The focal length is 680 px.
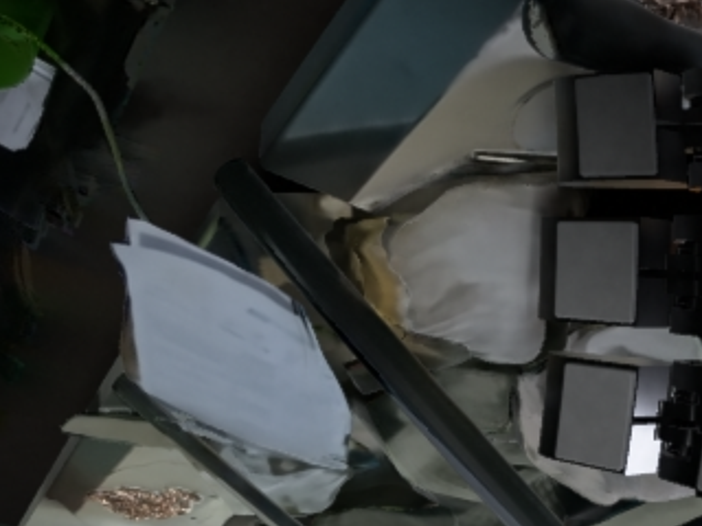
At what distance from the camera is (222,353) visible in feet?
0.86

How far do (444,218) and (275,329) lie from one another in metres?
0.07

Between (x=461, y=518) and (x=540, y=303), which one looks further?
(x=461, y=518)

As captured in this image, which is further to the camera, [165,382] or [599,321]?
[165,382]

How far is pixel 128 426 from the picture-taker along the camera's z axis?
378mm

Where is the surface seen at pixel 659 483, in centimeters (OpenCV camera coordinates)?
(11.5, 7.7, 22.2)

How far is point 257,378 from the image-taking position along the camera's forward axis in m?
0.27

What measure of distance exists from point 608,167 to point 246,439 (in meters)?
0.24

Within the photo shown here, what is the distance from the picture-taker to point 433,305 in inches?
8.51

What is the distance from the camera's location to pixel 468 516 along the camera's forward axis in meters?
0.34

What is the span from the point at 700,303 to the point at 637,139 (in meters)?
0.04

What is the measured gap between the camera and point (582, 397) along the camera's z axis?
16.8 centimetres

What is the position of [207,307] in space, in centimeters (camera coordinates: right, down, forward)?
(-5.3, 1.6, 24.4)

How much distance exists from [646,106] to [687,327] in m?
0.06

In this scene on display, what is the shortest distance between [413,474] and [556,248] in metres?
0.17

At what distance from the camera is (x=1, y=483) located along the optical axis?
169.6cm

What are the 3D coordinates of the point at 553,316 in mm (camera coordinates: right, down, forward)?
(56, 14, 181)

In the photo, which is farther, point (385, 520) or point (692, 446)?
point (385, 520)

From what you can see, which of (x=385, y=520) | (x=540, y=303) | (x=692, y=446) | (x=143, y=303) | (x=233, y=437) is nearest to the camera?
(x=692, y=446)

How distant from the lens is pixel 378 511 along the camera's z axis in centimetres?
38.9

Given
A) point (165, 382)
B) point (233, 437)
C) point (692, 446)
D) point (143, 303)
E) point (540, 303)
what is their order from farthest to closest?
point (233, 437) → point (165, 382) → point (143, 303) → point (540, 303) → point (692, 446)

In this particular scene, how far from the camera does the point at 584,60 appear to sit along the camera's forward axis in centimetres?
16.6

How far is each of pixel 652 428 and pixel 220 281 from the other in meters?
0.15
